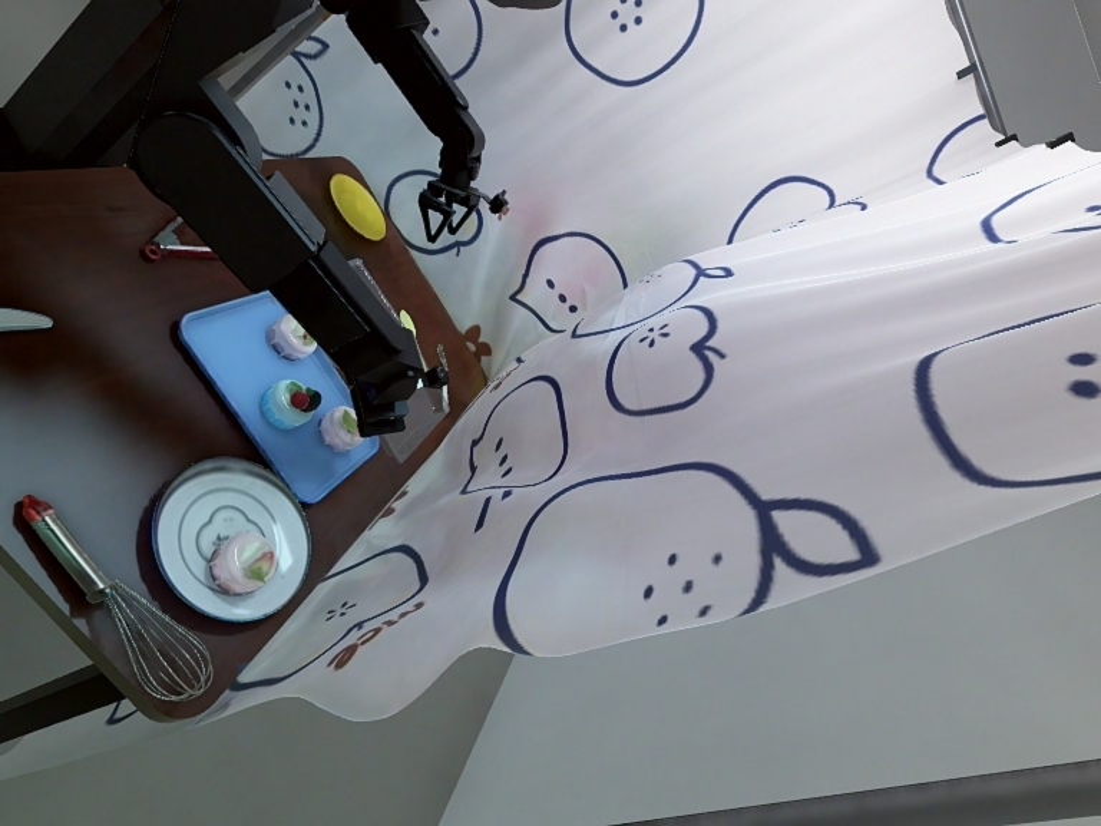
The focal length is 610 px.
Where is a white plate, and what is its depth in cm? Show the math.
Location: (198, 522)
Edge pixels: (172, 479), (290, 598)
Size in the image = √((290 − 172)² + (598 − 479)²) = 168 px
Actual size ≈ 20.1 cm
Depth = focal length × actual size ÷ size in the image = 610 × 20.1 ÷ 168 = 73.0 cm
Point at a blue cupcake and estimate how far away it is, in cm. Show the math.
Location: (283, 409)
Edge pixels: (264, 392), (310, 415)
Size in the image = √((310 − 264)² + (415 − 392)²) = 51 px
Actual size ≈ 7.1 cm
Depth = focal length × actual size ÷ size in the image = 610 × 7.1 ÷ 51 = 84.9 cm
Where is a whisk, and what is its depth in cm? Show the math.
Location: (98, 580)
Edge pixels: (24, 517), (200, 693)
Size in the image = √((200 − 24)² + (693 − 517)²) = 249 px
Actual size ≈ 23.6 cm
Depth = focal length × actual size ÷ size in the image = 610 × 23.6 ÷ 249 = 57.8 cm
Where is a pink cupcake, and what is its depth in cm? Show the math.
Location: (344, 438)
Edge pixels: (333, 408), (344, 451)
Size in the image = √((344 − 333)² + (451 − 408)²) = 44 px
Actual size ≈ 6.9 cm
Depth = focal length × actual size ÷ size in the image = 610 × 6.9 ÷ 44 = 95.7 cm
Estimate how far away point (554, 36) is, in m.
1.153
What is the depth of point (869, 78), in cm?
109.3
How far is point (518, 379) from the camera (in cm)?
104.3
